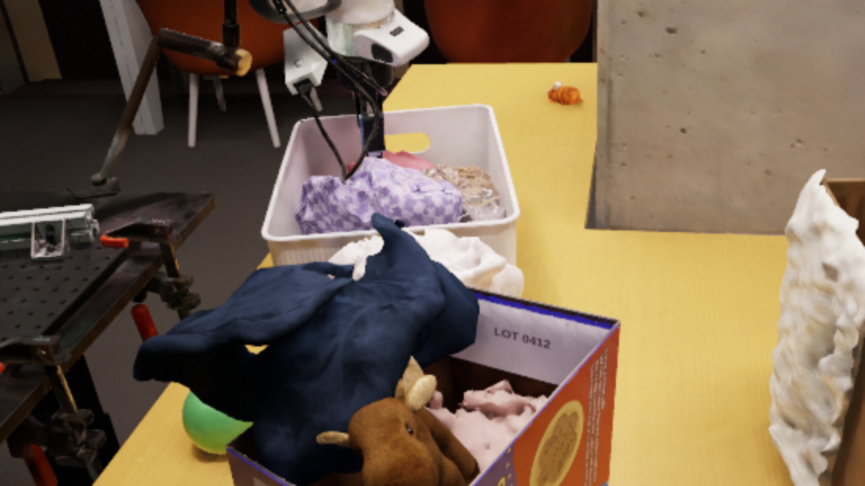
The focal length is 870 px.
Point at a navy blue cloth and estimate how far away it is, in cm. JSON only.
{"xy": [358, 336], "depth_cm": 53.7}
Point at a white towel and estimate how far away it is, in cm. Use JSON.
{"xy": [807, 409], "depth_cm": 73.6}
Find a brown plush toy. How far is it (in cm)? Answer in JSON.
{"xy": [400, 427], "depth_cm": 50.1}
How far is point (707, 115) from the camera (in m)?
1.156
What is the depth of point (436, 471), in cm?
48.4
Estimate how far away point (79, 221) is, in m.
1.110
